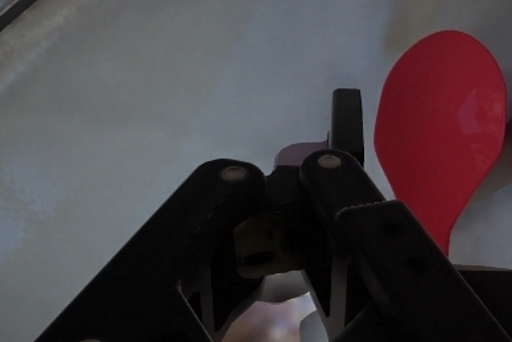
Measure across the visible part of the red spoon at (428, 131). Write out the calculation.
Actual span: about 3.6 cm
Edge pixels: (378, 106), (493, 163)
Span in pixels = sqrt((493 - 378)^2 + (163 - 106)^2) = 128 px
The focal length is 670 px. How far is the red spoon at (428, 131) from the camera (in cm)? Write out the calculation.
Depth = focal length * actual span / span in pixels = 670 * 3.6 / 128 = 18.8 cm
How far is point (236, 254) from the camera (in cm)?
12.5
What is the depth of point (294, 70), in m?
0.184
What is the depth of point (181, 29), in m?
0.181
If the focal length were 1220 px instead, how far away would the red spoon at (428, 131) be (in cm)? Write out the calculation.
Depth = focal length * actual span / span in pixels = 1220 * 3.6 / 128 = 34.3 cm
